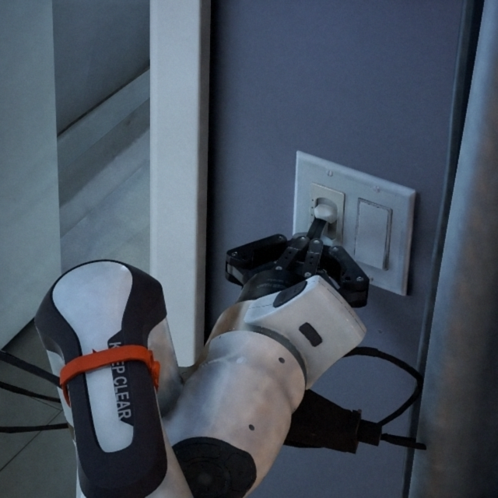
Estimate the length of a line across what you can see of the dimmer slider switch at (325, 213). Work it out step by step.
Real span: about 2.1 cm
Edges: (314, 209), (336, 217)
Span in pixels = sqrt((336 - 314)^2 + (217 - 209)^2) = 23 px
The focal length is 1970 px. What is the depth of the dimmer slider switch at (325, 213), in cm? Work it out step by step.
Depth = focal length * real span / span in pixels = 1970 * 2.1 / 23 = 179.9 cm
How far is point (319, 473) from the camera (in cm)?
193.2
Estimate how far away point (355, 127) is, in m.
1.682
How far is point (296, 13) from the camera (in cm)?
165.0
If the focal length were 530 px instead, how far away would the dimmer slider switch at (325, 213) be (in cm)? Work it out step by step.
Depth = focal length * real span / span in pixels = 530 * 2.1 / 23 = 48.4 cm
